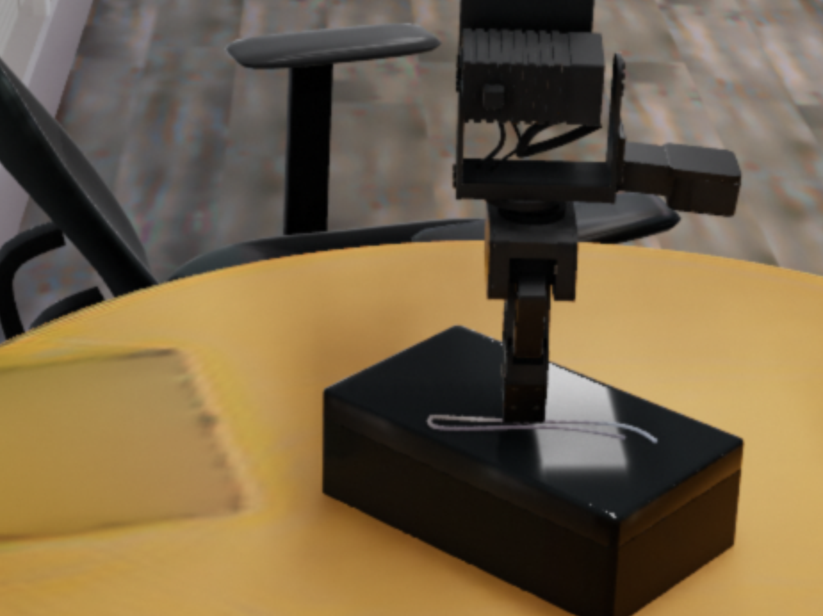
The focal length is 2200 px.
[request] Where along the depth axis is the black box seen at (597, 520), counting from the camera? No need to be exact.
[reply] About 1.3 meters from the camera.
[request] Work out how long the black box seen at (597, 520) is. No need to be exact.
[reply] I'd say 0.3 meters.
